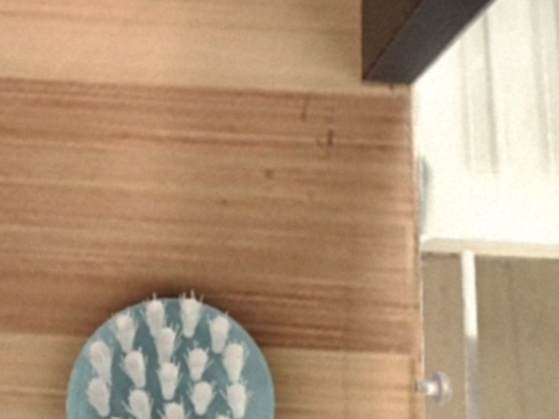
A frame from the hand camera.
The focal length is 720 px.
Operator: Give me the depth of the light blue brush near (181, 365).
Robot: Around 0.150 m.
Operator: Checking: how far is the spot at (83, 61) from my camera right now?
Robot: Maybe 0.170 m.
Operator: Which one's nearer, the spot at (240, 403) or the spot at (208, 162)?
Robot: The spot at (240, 403) is closest.
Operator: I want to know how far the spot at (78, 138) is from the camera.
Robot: Maybe 0.167 m.
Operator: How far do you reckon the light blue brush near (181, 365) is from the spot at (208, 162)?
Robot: roughly 0.048 m
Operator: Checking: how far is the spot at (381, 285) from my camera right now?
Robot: Somewhere near 0.172 m.
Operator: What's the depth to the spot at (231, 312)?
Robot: About 0.166 m.
